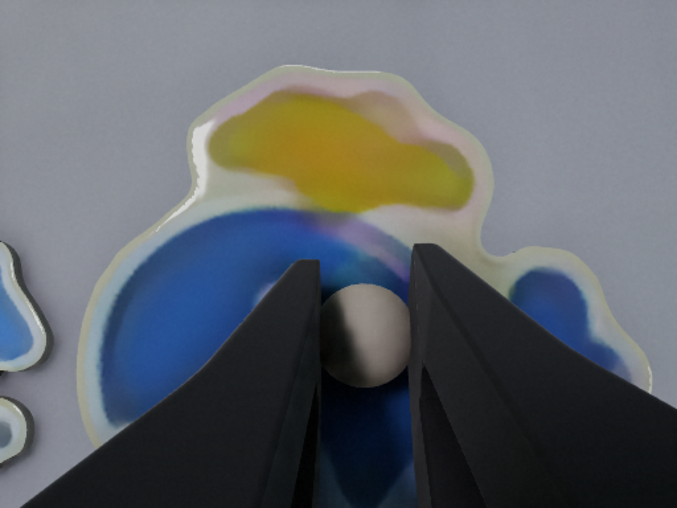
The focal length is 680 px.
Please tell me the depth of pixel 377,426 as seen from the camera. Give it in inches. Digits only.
3.6
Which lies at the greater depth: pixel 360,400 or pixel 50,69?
pixel 50,69
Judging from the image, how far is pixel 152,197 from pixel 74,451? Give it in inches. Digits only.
2.4
